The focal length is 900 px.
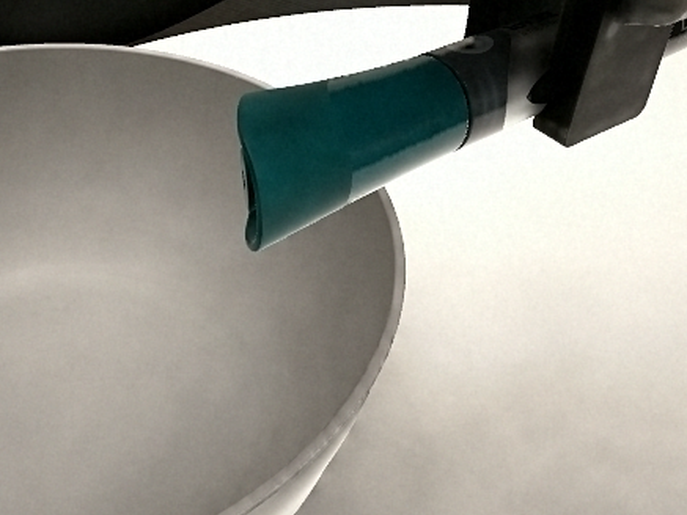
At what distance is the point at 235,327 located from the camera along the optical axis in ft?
0.85

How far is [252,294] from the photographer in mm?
262

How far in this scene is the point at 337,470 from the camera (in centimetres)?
23.6

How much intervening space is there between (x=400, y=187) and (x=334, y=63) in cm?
9.0

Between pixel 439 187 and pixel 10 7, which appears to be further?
pixel 10 7

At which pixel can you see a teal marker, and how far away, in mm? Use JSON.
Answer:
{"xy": [489, 77], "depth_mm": 140}

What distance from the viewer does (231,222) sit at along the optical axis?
0.878ft

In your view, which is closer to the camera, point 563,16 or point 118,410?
point 563,16

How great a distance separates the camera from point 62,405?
0.788 feet

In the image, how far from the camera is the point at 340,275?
23.6 centimetres

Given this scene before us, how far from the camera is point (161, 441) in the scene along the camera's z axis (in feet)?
0.77

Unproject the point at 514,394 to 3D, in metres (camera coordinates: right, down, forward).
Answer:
(0.049, 0.039, 0.259)

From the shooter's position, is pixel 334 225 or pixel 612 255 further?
pixel 612 255

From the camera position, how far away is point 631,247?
1.018 ft

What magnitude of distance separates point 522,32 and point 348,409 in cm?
7.2

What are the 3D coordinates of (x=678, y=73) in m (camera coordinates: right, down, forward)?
(0.147, -0.081, 0.401)

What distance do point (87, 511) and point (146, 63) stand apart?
4.85 inches
